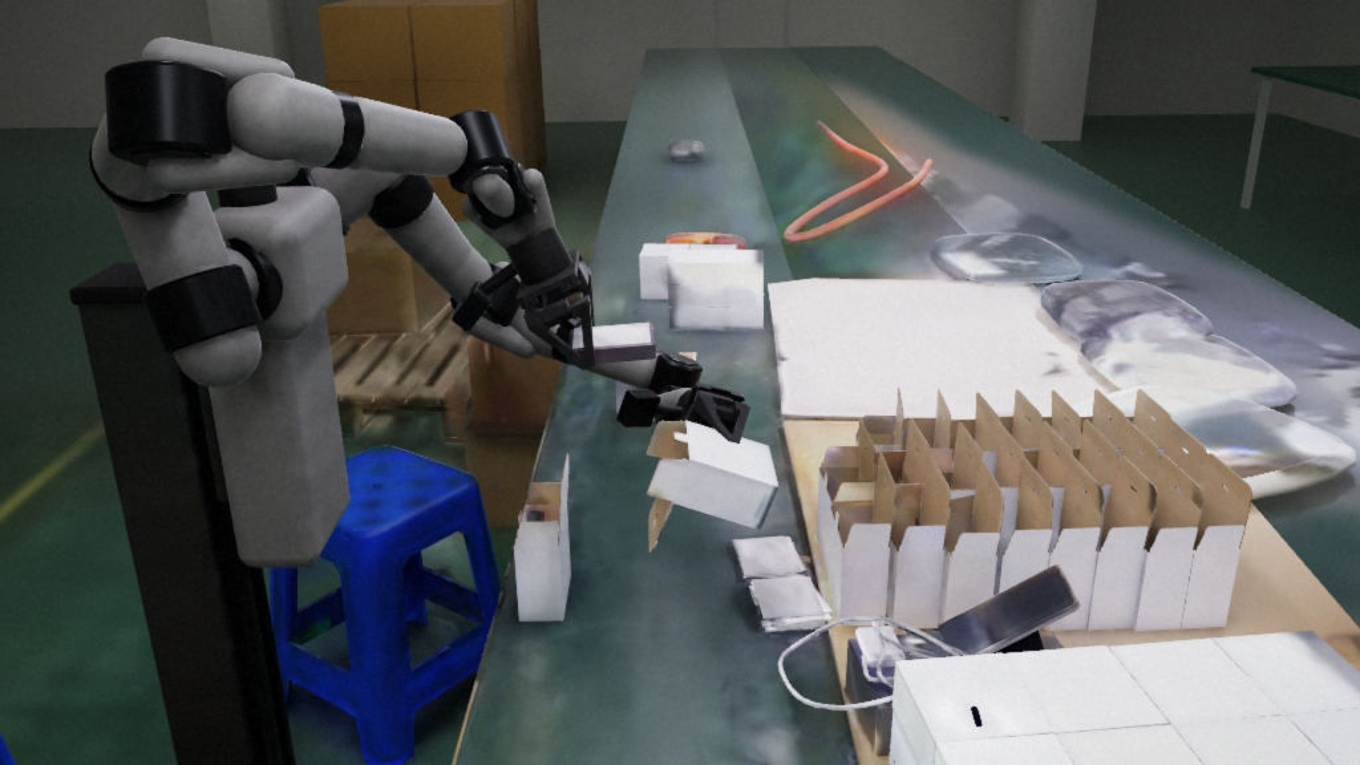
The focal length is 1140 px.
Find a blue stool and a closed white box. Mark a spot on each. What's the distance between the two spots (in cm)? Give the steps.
Blue stool: pixel (397, 530), depth ≈ 222.4 cm
Closed white box: pixel (707, 274), depth ≈ 230.7 cm
Gap in the image plane ≈ 78.9 cm
Depth gap = 230.7 − 222.4 = 8.3 cm
Straight-line distance = √(gap in the image plane² + depth gap²) = √(78.9² + 8.3²) = 79.3 cm
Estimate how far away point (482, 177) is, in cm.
106.4
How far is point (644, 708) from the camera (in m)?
1.208
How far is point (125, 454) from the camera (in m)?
1.292
